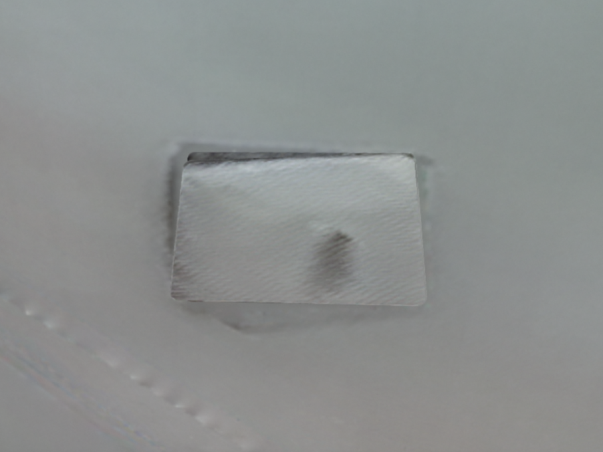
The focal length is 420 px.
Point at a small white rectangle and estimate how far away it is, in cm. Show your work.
Pixel: (341, 248)
Edges: (176, 228), (421, 228)
Span in the image = 421 - 176 = 245 px
True span: about 11.3 cm
Distance = focal length * true span / span in the image = 420 * 11.3 / 245 = 19.4 cm
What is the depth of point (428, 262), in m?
0.201
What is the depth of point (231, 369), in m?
0.232
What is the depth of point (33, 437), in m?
0.261
